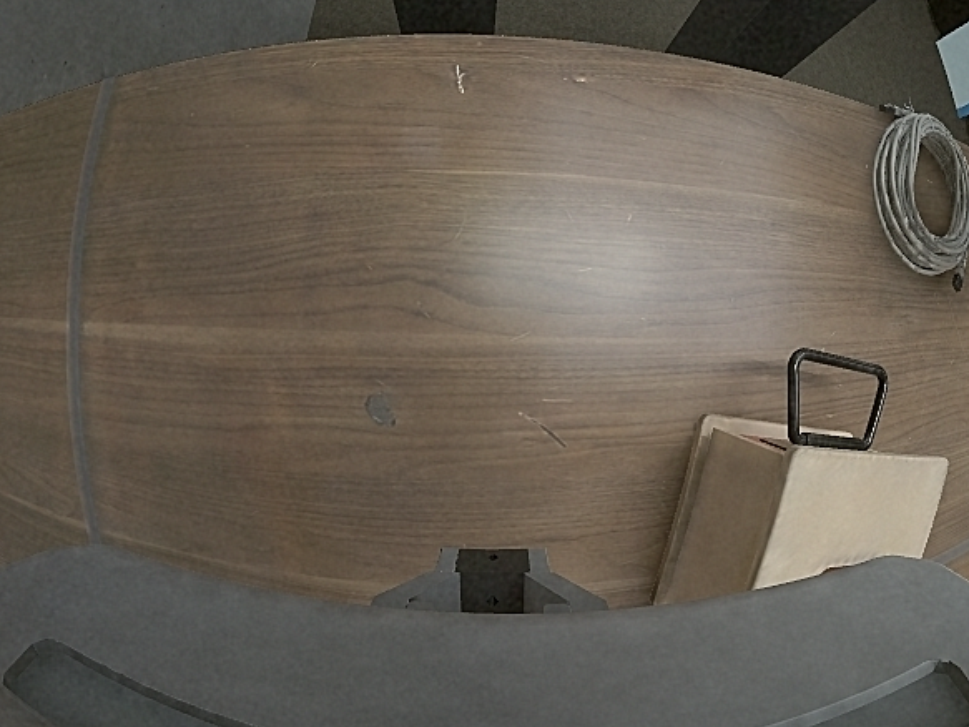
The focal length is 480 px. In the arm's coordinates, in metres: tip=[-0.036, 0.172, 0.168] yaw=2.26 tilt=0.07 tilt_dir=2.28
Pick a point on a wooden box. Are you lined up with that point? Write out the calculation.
Wooden box: at (747, 533)
Where the gripper would land: (484, 438)
Error right in the picture ≈ 0.144 m
Error up in the picture ≈ -0.046 m
Picture right, in the arm's axes = (cos(yaw), sin(yaw)) = (cos(2.26), sin(2.26)) = (-0.636, 0.772)
Picture up, in the arm's axes = (-sin(yaw), cos(yaw)) = (-0.772, -0.636)
Move = error right × picture right + error up × picture up = 0.144 × (-0.636, 0.772) + (-0.046) × (-0.772, -0.636) = (-0.056, 0.140) m
Goal = tip + move = (-0.036, 0.172) + (-0.056, 0.140) = (-0.092, 0.312) m
Distance to move = √((-0.056)² + 0.140²) = 0.151 m
Lined up (within 0.02 m)? 0.151 ≥ 0.02, so no
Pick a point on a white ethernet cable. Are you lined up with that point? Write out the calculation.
White ethernet cable: at (926, 253)
Where the gripper would land: (484, 438)
Error right in the picture ≈ 0.379 m
Error up in the picture ≈ 0.132 m
Picture right, in the arm's axes = (cos(yaw), sin(yaw)) = (cos(2.26), sin(2.26)) = (-0.636, 0.772)
Picture up, in the arm's axes = (-sin(yaw), cos(yaw)) = (-0.772, -0.636)
Move = error right × picture right + error up × picture up = 0.379 × (-0.636, 0.772) + 0.132 × (-0.772, -0.636) = (-0.343, 0.209) m
Goal = tip + move = (-0.036, 0.172) + (-0.343, 0.209) = (-0.379, 0.381) m
Distance to move = √((-0.343)² + 0.209²) = 0.402 m
Lined up (within 0.02 m)? 0.402 ≥ 0.02, so no
